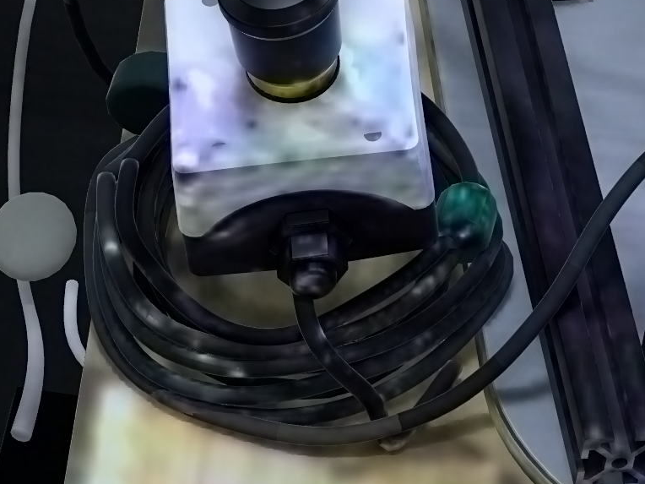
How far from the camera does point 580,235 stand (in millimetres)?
1108

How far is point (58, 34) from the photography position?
95.41 inches

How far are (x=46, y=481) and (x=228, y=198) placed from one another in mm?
520

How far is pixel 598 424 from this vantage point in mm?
1045

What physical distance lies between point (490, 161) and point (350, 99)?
11.7 centimetres

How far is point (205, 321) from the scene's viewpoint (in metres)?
1.07

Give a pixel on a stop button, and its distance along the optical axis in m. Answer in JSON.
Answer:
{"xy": [260, 79], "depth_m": 1.039}

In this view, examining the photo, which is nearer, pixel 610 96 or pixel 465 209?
pixel 465 209

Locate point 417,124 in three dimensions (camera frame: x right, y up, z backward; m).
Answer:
(0.029, 0.036, -1.042)

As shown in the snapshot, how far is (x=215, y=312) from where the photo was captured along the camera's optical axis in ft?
3.64

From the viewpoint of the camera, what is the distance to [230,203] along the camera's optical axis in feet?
3.45

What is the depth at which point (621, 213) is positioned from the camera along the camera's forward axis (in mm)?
1141

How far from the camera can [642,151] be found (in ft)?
3.81

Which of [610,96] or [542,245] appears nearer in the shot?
[542,245]

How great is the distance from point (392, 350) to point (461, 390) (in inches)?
1.04

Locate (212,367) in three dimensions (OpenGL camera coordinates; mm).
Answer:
(-34, -39, -1069)

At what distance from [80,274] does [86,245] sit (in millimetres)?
1157
